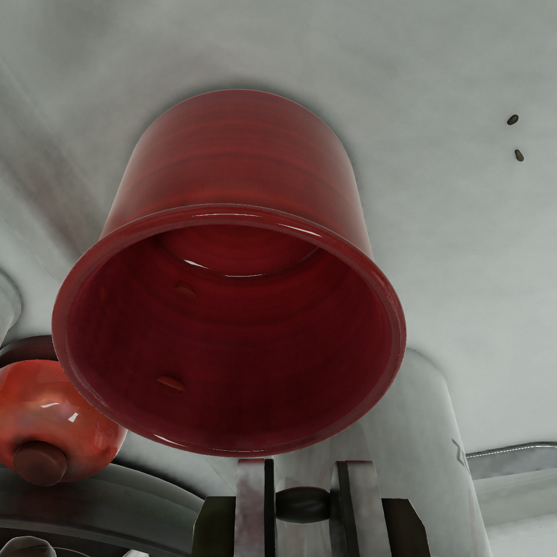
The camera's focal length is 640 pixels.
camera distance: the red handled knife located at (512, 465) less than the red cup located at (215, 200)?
No
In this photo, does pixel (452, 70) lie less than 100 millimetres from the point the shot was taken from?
No
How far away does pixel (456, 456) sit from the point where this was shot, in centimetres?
24.6 centimetres
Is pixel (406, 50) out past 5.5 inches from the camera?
Yes
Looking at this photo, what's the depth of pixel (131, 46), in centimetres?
19.6 centimetres
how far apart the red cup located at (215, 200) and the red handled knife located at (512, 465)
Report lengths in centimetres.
24.9 centimetres
